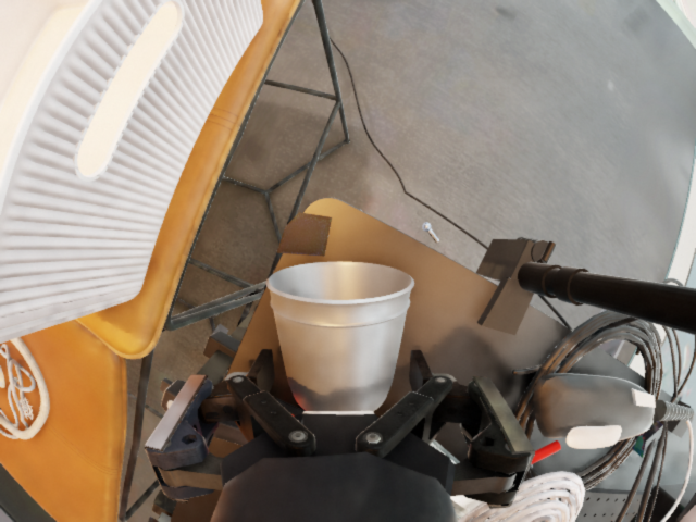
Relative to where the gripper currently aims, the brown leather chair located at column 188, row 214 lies 130 millimeters left and 93 millimeters up.
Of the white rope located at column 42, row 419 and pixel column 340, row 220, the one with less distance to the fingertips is pixel column 340, row 220.
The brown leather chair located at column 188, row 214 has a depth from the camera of 250 millimeters.
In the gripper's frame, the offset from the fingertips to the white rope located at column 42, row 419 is 404 millimeters left, 156 millimeters down and 32 millimeters forward.
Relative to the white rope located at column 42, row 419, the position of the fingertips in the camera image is higher.
